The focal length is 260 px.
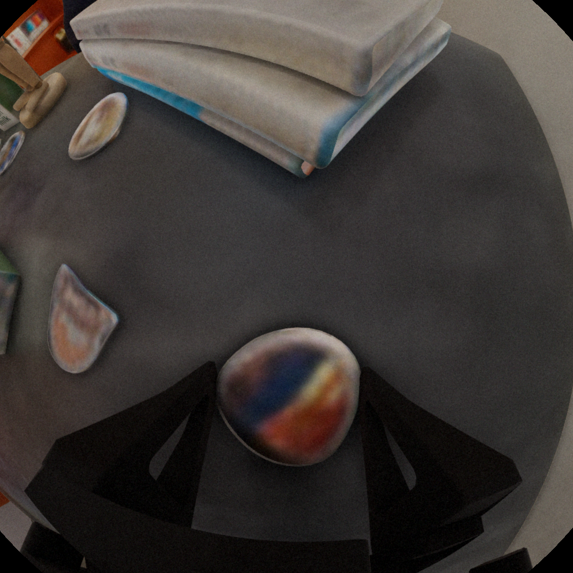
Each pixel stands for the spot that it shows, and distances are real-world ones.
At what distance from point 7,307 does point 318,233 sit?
24.2 centimetres

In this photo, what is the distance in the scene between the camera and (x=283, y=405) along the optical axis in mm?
106

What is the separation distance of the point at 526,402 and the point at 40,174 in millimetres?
418

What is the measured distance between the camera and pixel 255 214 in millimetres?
127

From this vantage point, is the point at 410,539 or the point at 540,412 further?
the point at 540,412

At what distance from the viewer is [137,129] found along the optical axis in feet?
0.443

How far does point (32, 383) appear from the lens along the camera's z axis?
12.1 centimetres

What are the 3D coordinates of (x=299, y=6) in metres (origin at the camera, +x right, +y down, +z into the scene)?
(0.005, -0.103, 0.056)

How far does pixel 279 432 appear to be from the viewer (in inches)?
4.08

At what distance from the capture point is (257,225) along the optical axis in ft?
0.414

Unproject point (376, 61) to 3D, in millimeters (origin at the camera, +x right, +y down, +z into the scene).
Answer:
(31, -76, 60)

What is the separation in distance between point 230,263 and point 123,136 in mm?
128

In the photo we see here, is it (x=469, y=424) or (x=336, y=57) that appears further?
(x=469, y=424)

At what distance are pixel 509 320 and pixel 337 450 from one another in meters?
0.128

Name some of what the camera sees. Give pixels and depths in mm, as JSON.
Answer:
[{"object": "small cream oval trinket", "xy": [108, 125], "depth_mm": 133}, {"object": "flat fan-shaped trinket", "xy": [74, 346], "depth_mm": 119}]

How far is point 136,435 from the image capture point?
1.91 inches

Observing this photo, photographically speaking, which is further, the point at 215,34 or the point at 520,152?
the point at 520,152

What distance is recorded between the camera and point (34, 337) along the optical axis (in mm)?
124
